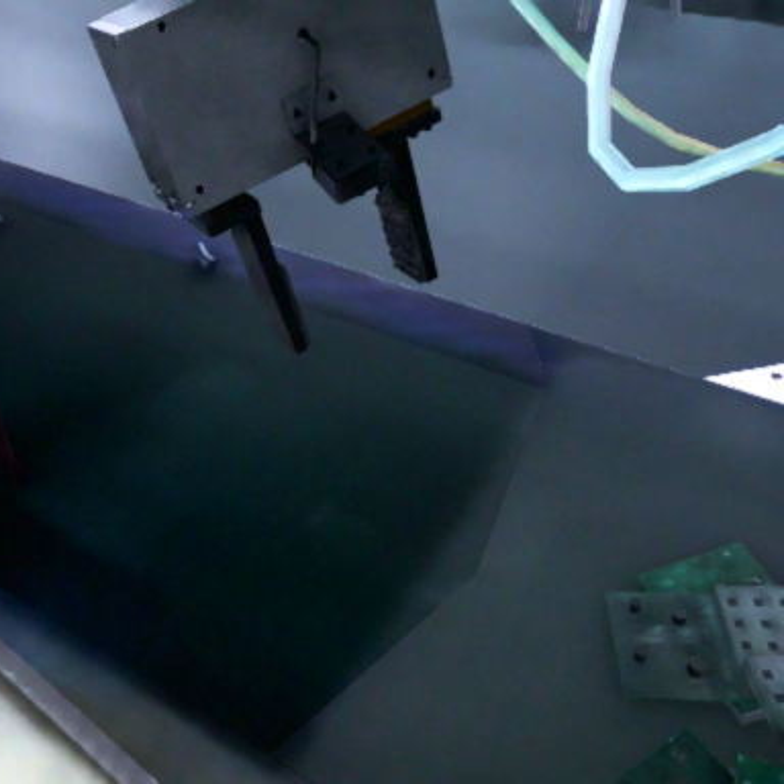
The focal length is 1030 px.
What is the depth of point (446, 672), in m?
0.47
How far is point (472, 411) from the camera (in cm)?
60.0
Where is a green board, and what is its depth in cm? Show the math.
Position in the image: (687, 576)
Endpoints: (637, 579), (759, 564)
Span in pixels = sqrt((759 - 637)^2 + (579 - 564)^2) = 123 px
Real span ≈ 5.8 cm
Depth = focal length * real span / span in pixels = 1030 * 5.8 / 123 = 48.6 cm
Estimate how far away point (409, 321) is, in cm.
67.1
